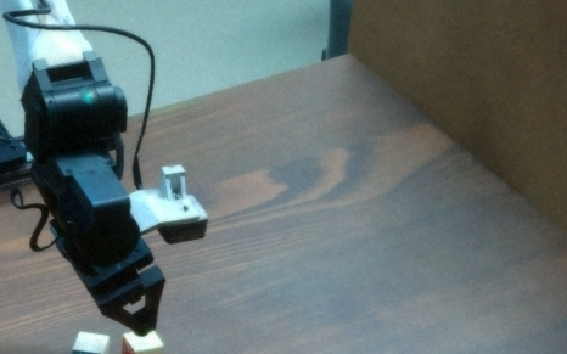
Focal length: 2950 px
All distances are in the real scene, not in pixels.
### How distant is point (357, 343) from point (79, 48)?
roughly 0.46 m

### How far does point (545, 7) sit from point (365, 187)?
roughly 0.28 m

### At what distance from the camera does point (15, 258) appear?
roughly 2.98 m

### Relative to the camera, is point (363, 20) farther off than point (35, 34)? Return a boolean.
true

